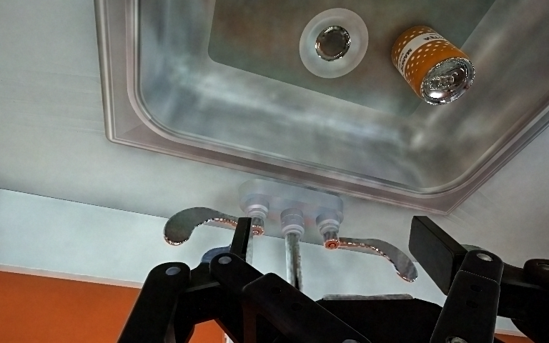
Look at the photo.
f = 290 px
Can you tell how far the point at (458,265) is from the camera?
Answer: The point at (458,265) has a depth from the camera of 11.9 centimeters.
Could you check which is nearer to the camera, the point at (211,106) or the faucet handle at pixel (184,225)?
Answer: Of the faucet handle at pixel (184,225) and the point at (211,106), the one nearer the lens is the faucet handle at pixel (184,225).
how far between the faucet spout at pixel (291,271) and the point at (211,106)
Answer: The faucet spout at pixel (291,271) and the point at (211,106) sit about 23.5 centimeters from each other.
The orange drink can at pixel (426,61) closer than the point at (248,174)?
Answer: yes
